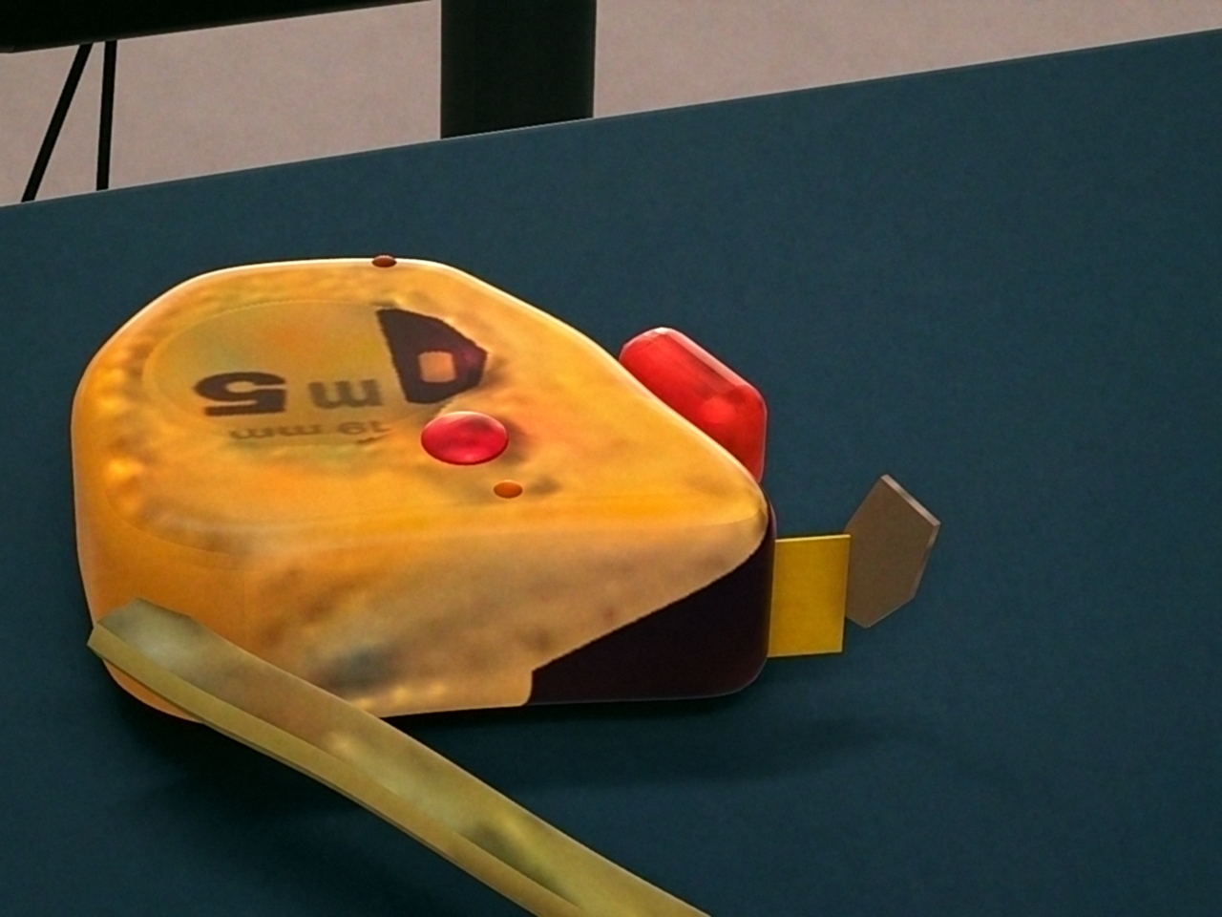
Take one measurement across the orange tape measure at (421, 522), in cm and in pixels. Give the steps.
True span ≈ 9.0 cm
Endpoints: (100, 348), (733, 692)
Apparent span = √((733 − 100)² + (692 − 348)²) = 720 px
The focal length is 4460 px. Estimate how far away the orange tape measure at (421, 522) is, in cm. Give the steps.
Distance = focal length × true span ÷ apparent span = 4460 × 9.0 ÷ 720 = 55.8 cm
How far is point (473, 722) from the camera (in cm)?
55.5
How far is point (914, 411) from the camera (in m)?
0.611
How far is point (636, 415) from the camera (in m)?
0.550
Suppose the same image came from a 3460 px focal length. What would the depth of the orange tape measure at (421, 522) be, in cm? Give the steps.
Distance = focal length × true span ÷ apparent span = 3460 × 9.0 ÷ 720 = 43.2 cm
